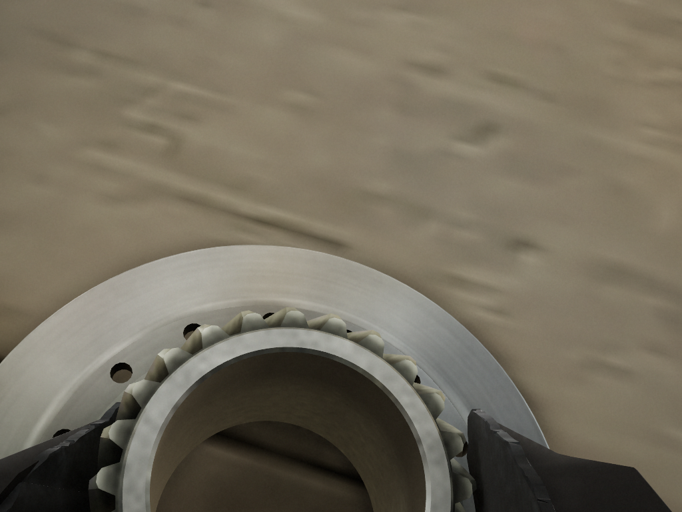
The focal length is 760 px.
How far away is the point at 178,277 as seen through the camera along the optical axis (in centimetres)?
14.5

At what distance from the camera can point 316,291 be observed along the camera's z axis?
147 mm

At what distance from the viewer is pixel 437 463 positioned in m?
0.095

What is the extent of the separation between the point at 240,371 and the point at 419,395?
2.4 centimetres

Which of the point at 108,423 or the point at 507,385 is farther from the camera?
the point at 507,385

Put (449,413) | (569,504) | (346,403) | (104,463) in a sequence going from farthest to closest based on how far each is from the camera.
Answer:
(449,413) > (346,403) > (104,463) > (569,504)

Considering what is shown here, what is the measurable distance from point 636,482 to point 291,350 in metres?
0.044

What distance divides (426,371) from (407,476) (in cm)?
3.8

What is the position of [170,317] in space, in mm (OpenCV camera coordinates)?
(-31, 11, 139)

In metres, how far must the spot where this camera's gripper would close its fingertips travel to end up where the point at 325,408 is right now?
0.008

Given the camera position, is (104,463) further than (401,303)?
No

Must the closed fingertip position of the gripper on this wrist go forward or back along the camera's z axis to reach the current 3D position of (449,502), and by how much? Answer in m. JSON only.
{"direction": "back", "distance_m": 0.022}

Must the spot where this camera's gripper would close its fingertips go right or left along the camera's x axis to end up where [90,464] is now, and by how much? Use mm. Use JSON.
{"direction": "left", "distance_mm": 25}

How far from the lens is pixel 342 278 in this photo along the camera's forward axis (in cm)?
15.0

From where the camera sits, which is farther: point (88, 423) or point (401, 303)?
point (401, 303)

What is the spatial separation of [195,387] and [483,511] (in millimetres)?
40

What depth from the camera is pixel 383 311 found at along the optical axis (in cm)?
14.8

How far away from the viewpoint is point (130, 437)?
92mm

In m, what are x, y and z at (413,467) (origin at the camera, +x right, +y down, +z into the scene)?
(0.010, 0.028, 0.101)

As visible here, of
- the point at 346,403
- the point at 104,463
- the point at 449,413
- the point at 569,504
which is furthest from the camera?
the point at 449,413

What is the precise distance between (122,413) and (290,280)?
5.7cm

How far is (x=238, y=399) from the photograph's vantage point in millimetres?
119

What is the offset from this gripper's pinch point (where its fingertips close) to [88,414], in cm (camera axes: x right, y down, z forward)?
(-3.5, 0.1, 1.2)

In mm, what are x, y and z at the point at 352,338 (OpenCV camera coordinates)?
(2, 11, 105)

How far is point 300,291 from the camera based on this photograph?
5.78 inches

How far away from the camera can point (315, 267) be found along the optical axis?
0.151 meters
